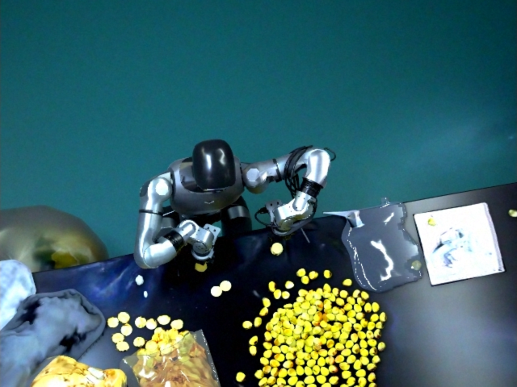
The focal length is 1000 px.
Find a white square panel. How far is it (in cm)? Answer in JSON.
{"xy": [457, 239], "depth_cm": 307.0}
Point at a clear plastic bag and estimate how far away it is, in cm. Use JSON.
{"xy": [374, 253], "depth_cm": 299.2}
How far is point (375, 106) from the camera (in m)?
4.149
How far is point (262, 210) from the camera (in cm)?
286.7
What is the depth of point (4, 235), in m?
3.075
